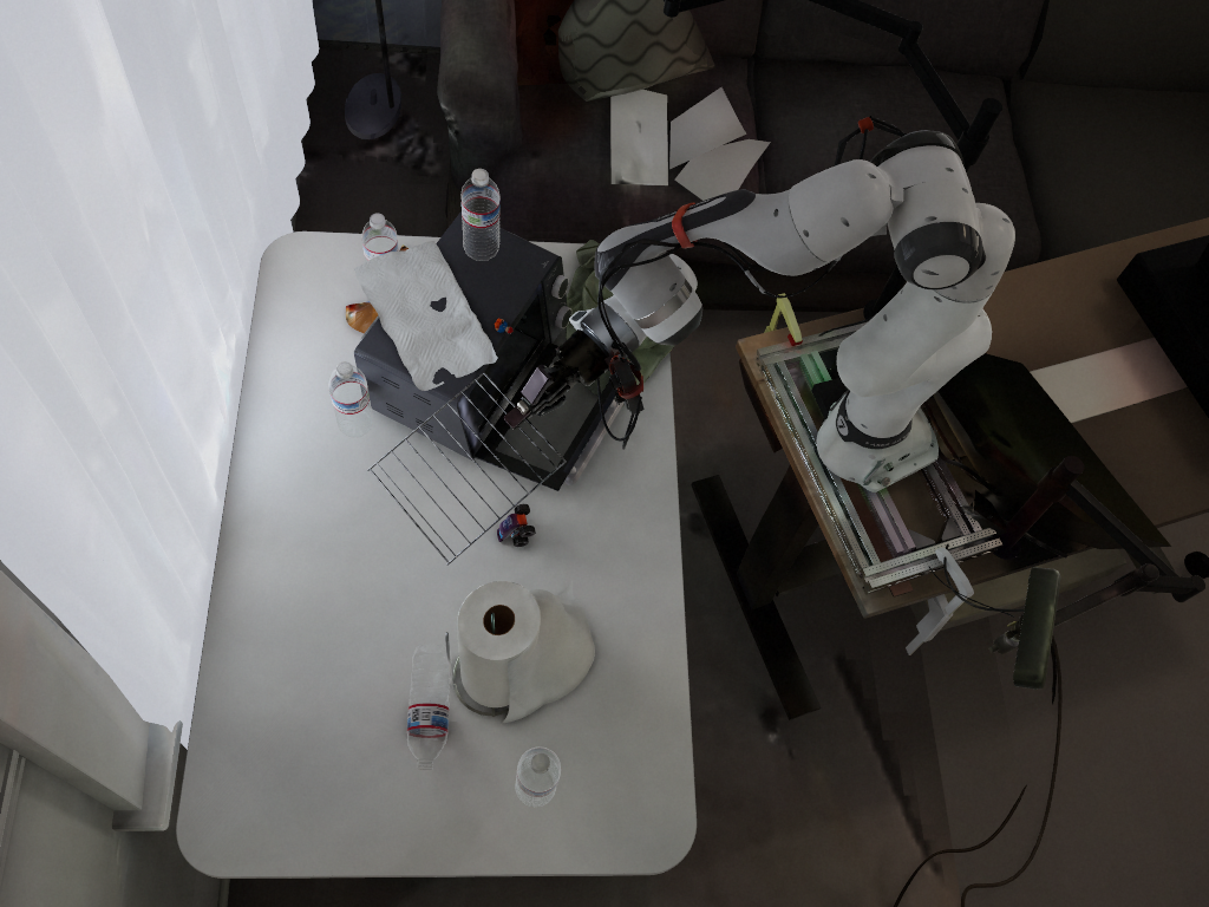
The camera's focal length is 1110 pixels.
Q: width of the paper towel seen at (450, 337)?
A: ~0.5 feet
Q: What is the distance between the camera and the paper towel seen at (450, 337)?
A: ~6.1 feet
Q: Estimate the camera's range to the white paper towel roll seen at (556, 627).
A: ~5.4 feet
